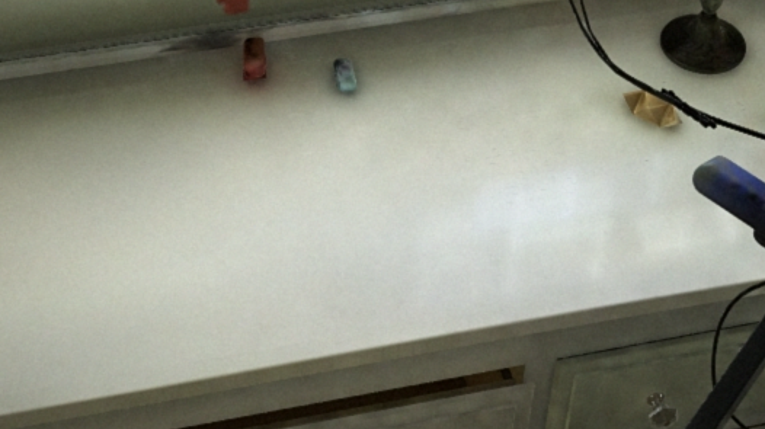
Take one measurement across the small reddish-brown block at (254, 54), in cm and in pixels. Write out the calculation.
Physical span ≈ 4.4 cm
Edge pixels: (254, 38), (254, 79)
Apparent span = 79 - 38 = 41 px
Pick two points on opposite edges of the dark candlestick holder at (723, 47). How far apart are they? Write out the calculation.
Physical span ≈ 8.5 cm
Edge pixels: (682, 16), (744, 58)
Apparent span = √((744 - 682)² + (58 - 16)²) = 75 px
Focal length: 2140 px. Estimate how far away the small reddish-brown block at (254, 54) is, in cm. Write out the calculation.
Depth = focal length × physical span / apparent span = 2140 × 4.4 / 41 = 229.7 cm
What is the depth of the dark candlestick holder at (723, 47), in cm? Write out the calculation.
Depth = focal length × physical span / apparent span = 2140 × 8.5 / 75 = 242.5 cm
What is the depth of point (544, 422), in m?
2.208
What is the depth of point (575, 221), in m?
2.145
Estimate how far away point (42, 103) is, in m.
2.207
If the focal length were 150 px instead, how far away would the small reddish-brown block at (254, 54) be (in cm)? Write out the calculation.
Depth = focal length × physical span / apparent span = 150 × 4.4 / 41 = 16.1 cm
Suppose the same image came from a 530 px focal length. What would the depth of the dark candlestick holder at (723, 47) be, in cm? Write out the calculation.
Depth = focal length × physical span / apparent span = 530 × 8.5 / 75 = 60.1 cm
